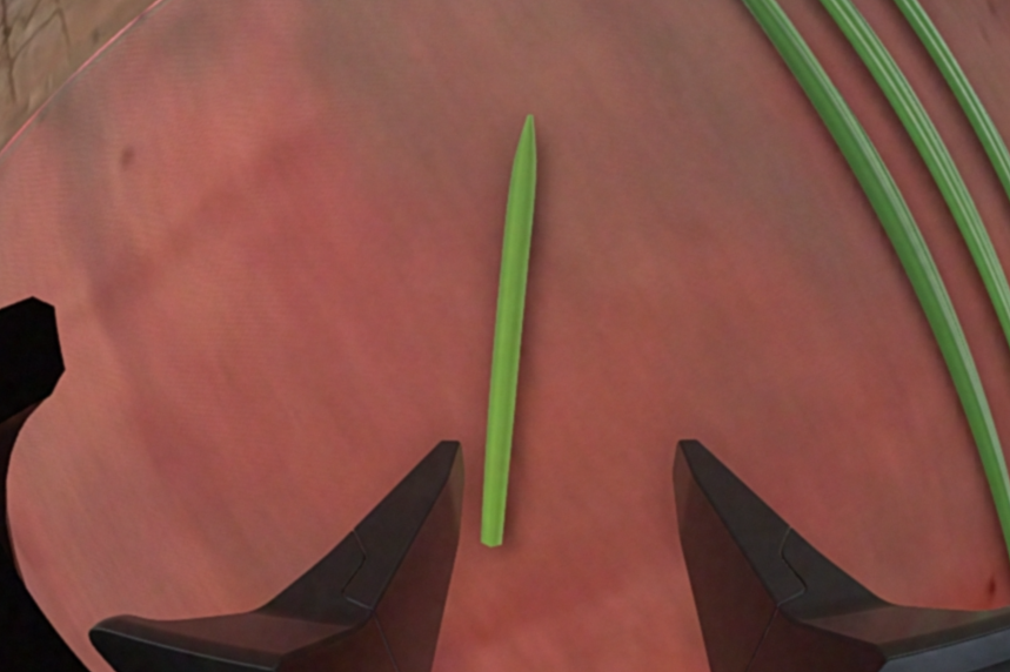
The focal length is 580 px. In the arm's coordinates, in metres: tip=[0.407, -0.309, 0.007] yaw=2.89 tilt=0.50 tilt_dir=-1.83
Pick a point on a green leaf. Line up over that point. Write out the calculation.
Green leaf: at (495, 494)
Going straight down, the gripper lands at: (566, 440)
Gap right in the image: about -0.017 m
Gap up in the image: about -0.014 m
Image right, in the arm's axes = (cos(yaw), sin(yaw)) = (cos(2.89), sin(2.89)) = (-0.969, 0.249)
Image up, in the arm's axes = (-sin(yaw), cos(yaw)) = (-0.249, -0.969)
Move = gap right * image right + gap up * image up = -0.017 * (-0.969, 0.249) + (-0.014) * (-0.249, -0.969) = (0.020, 0.009) m
Target = tip + move = (0.407, -0.309) + (0.020, 0.009) = (0.427, -0.300) m
Distance to move = sqrt(0.020^2 + 0.009^2) = 0.022 m
Already lined up (within 0.02 m)? 0.022 >= 0.02, so no
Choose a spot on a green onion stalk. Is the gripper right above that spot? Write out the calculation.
Green onion stalk: at (791, 42)
Going straight down, the gripper lands at: (566, 440)
Gap right in the image: about 0.063 m
Gap up in the image: about 0.109 m
Image right, in the arm's axes = (cos(yaw), sin(yaw)) = (cos(2.89), sin(2.89)) = (-0.969, 0.249)
Image up, in the arm's axes = (-sin(yaw), cos(yaw)) = (-0.249, -0.969)
Move = gap right * image right + gap up * image up = 0.063 * (-0.969, 0.249) + 0.109 * (-0.249, -0.969) = (-0.088, -0.090) m
Target = tip + move = (0.407, -0.309) + (-0.088, -0.090) = (0.319, -0.399) m
Distance to move = sqrt((-0.088)^2 + (-0.090)^2) = 0.126 m
Lined up (within 0.02 m)? 0.126 >= 0.02, so no
